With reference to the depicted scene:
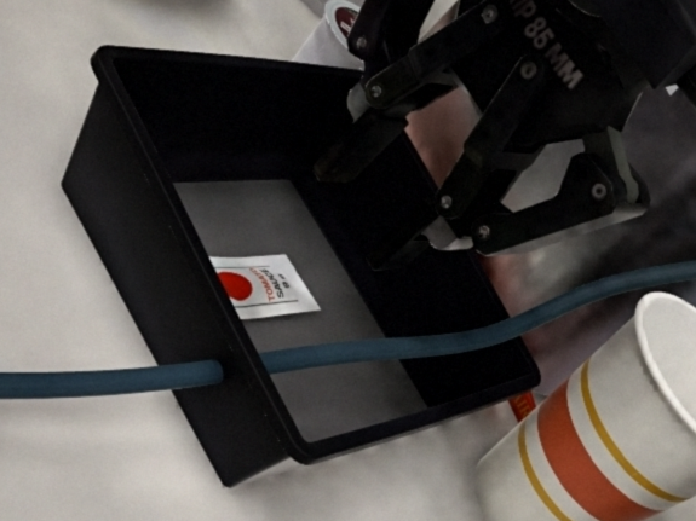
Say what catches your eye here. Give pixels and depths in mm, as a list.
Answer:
- paper cup [605,464]: 500 mm

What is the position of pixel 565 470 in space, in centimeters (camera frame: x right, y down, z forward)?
(9.1, 8.8, 51.3)

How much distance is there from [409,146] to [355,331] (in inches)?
3.52

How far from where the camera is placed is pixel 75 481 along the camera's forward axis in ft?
1.357

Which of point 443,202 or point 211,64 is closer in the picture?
point 443,202

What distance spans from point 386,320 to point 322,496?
116 millimetres

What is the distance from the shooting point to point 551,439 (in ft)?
1.703

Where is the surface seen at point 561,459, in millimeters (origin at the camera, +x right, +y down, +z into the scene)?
(89, 83, 514)

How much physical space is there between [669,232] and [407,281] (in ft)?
0.410

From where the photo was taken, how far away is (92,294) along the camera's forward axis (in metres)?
0.472

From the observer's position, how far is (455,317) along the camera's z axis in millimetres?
562

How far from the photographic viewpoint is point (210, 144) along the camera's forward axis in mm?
542

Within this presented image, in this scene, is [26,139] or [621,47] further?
[26,139]

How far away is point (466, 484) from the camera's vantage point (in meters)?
0.552

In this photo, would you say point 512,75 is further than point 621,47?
Yes

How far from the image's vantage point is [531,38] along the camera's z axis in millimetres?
425

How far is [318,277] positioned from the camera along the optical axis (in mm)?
571

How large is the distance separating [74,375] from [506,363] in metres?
0.214
